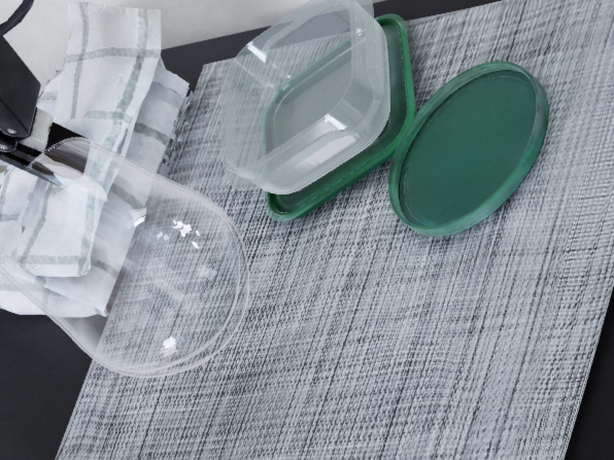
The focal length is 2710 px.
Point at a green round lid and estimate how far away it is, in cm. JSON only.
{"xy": [495, 139], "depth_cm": 116.8}
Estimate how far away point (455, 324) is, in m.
1.128
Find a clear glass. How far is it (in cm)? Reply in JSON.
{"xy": [112, 226], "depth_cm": 117.4}
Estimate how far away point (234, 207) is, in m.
1.293
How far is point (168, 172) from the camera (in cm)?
135.0
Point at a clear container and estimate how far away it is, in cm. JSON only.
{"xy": [292, 95], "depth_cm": 128.9}
